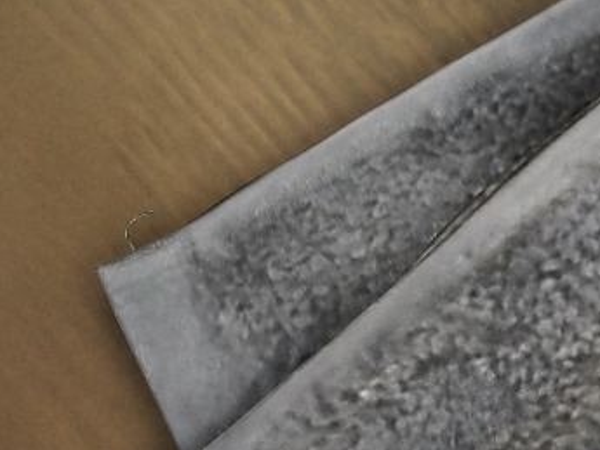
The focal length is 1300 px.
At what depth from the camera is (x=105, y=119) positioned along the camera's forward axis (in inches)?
8.42

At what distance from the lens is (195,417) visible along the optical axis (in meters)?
0.198

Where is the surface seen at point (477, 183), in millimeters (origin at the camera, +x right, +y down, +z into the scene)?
(28, -7, 203)

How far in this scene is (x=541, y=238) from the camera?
0.618ft

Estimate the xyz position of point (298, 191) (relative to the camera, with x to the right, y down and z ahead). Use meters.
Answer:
(0.000, -0.005, 0.205)

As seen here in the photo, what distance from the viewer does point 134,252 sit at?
20.3cm

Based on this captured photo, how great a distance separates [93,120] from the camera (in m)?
0.214

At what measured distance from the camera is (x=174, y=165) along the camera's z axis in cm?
21.3

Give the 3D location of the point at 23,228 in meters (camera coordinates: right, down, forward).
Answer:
(-0.043, 0.001, 0.211)

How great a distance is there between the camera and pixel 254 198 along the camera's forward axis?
0.206 metres

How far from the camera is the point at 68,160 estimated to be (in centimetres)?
21.3

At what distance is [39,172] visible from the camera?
212 millimetres
